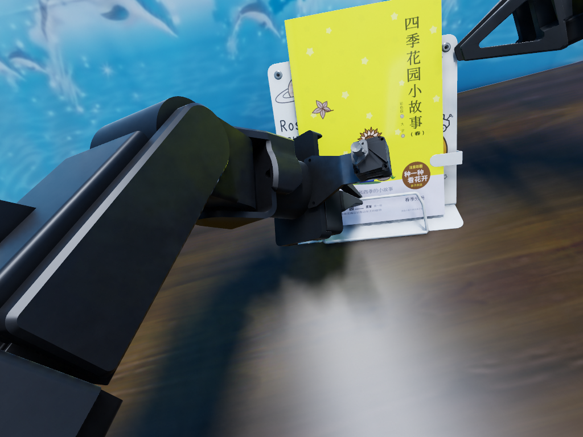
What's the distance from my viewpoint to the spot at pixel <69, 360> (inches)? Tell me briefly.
The spot at pixel <69, 360> has a depth from the camera of 4 inches.
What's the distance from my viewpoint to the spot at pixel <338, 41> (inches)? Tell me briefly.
The spot at pixel <338, 41> has a depth from the camera of 14 inches.
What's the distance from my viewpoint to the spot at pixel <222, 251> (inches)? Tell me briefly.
The spot at pixel <222, 251> has a depth from the camera of 16 inches.
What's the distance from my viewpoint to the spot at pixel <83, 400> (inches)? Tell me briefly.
The spot at pixel <83, 400> has a depth from the camera of 4 inches.
